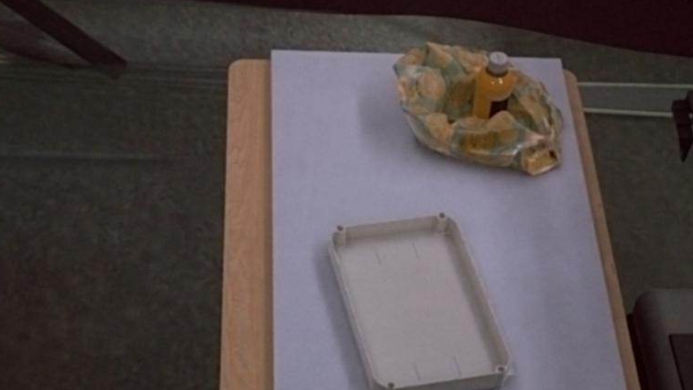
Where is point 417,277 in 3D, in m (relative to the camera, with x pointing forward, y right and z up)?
(2.395, 0.106, -0.123)

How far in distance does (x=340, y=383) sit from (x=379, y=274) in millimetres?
210

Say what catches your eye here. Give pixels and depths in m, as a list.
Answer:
- cream plastic tray [390,292]: 2.371 m
- crumpled patterned bag [437,83]: 2.628 m

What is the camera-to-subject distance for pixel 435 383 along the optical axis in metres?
2.217

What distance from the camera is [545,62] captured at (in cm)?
279.1

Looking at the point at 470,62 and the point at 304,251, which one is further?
the point at 470,62

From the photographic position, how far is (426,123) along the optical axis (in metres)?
2.558

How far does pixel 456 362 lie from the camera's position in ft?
7.490

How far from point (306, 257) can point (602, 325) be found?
1.482 ft

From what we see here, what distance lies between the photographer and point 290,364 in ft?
7.453

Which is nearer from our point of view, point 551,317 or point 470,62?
point 551,317

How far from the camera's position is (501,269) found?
2.431m

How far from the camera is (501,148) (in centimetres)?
255.4

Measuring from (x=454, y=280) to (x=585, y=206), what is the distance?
0.922 ft

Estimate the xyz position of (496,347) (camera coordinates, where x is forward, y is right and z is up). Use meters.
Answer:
(2.308, 0.215, -0.218)

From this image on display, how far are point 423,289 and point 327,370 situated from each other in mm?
209

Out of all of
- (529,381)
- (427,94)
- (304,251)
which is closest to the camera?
(529,381)

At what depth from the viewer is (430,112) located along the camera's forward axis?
2607 millimetres
